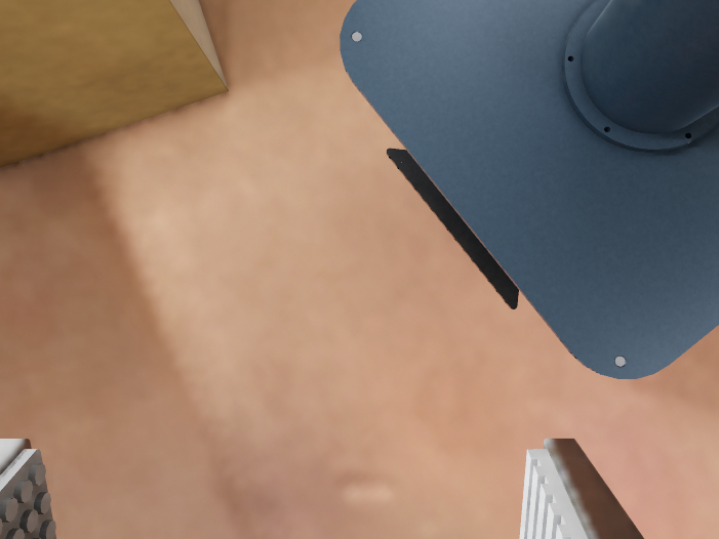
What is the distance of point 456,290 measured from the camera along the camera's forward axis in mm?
938

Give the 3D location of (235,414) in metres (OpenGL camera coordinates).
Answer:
(-0.181, -0.211, -0.933)

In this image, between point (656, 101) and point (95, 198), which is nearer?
point (656, 101)

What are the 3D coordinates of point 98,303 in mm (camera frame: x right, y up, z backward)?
(-385, -51, -952)

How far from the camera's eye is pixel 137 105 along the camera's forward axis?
915 mm

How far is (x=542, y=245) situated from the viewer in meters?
0.688

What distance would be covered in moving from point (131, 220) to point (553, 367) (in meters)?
0.661

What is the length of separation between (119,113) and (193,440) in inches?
19.05

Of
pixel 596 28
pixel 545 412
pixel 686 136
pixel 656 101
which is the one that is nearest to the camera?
pixel 656 101

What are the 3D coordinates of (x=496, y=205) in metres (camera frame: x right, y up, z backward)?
(0.150, 0.070, -0.693)

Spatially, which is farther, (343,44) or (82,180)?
(82,180)

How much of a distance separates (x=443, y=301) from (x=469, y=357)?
89mm

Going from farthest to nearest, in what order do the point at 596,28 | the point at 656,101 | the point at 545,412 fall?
1. the point at 545,412
2. the point at 596,28
3. the point at 656,101

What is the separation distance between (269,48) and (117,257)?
39.0 cm

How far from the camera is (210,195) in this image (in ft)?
3.150

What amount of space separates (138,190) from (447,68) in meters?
0.511

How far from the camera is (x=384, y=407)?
3.045ft

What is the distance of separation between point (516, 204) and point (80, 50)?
52.3cm

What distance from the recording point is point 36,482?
9.6cm

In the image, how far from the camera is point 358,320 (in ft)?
3.081

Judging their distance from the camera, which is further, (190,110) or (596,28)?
(190,110)

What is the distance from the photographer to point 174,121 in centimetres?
97.1

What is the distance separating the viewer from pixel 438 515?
0.914 m
